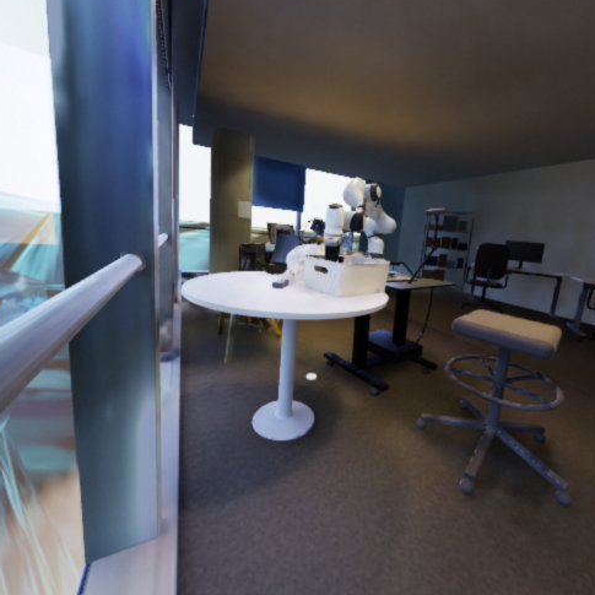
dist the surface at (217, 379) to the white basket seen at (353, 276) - 1.3 meters.
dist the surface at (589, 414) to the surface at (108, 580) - 2.5 meters.
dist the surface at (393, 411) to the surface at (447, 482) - 0.5 meters.
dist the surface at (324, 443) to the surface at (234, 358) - 1.1 meters.
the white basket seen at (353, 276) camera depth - 1.3 meters.
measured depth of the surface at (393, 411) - 1.7 meters.
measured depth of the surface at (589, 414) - 1.6 meters.
